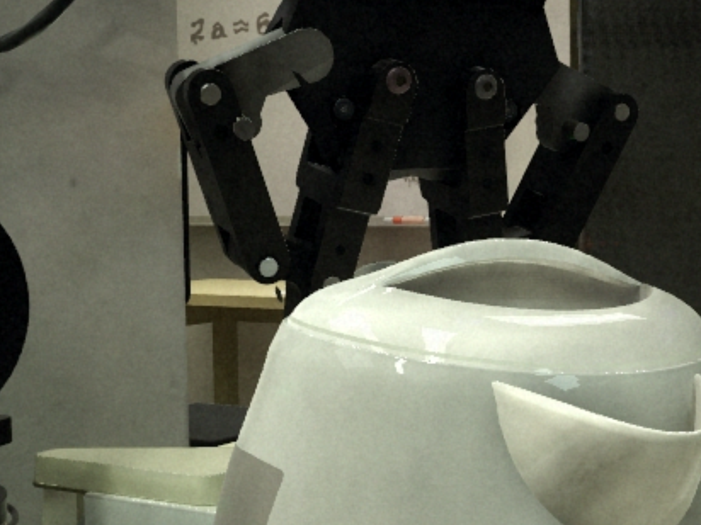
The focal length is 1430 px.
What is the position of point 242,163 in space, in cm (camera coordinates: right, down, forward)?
(-2.8, -2.5, 37.1)

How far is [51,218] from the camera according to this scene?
159.6 centimetres

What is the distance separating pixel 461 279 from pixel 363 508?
7.3 centimetres

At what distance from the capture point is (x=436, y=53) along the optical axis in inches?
15.14

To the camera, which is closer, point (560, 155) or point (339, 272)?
point (339, 272)

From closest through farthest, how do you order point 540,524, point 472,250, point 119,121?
1. point 540,524
2. point 472,250
3. point 119,121

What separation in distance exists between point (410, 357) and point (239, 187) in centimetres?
9.2

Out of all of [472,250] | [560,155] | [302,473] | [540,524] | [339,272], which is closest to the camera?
[540,524]

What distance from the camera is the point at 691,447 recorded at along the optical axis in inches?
10.64

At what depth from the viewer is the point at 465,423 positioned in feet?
0.955

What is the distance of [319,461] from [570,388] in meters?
0.056

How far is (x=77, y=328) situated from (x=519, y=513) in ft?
4.547

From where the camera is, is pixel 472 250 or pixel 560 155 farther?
pixel 560 155

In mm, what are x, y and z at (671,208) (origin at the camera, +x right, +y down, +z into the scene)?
(111, -19, 490)

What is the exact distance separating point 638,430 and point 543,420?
2.1 centimetres

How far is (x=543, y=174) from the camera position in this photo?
1.375ft

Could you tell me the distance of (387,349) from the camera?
30.4 centimetres

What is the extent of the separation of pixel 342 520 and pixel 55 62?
1366mm

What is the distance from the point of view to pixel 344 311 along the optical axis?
12.52 inches

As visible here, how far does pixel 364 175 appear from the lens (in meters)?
0.379

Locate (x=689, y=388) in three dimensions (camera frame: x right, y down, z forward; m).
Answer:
(0.073, 0.027, 0.305)

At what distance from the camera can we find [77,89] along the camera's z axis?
1.622 metres

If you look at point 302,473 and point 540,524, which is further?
point 302,473
